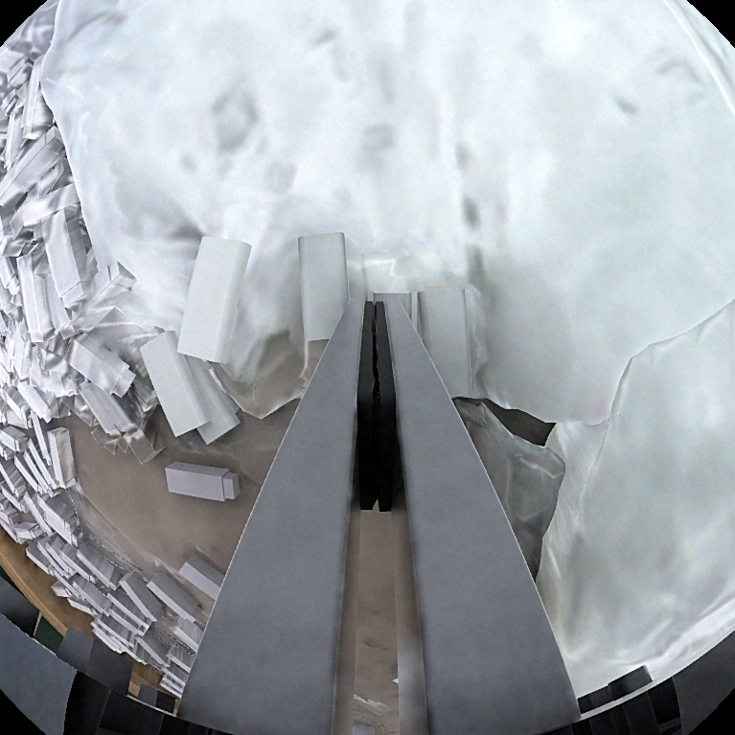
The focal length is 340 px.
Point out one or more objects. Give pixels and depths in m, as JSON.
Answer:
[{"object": "white block", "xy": [70, 272], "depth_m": 0.064}]

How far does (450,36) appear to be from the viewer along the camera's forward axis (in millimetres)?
45

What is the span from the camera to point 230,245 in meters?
0.077

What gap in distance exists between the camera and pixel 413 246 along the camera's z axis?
0.095 m

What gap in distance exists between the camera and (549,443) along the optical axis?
0.099 meters

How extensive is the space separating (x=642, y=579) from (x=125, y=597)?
8.20 inches

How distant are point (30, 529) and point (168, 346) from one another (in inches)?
6.40

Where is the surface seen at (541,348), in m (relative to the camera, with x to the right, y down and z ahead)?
(0.047, -0.005, 0.082)

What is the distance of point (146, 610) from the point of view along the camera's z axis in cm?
10.4

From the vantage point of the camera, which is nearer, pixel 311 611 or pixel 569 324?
pixel 311 611

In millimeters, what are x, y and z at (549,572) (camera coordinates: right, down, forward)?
(58, 65, 82)

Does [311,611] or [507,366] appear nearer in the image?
[311,611]

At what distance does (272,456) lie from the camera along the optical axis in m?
0.105

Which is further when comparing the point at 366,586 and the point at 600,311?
the point at 366,586

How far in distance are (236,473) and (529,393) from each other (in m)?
0.096

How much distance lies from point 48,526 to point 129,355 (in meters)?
0.123

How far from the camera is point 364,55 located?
5.2cm

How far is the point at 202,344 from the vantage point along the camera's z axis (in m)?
0.079
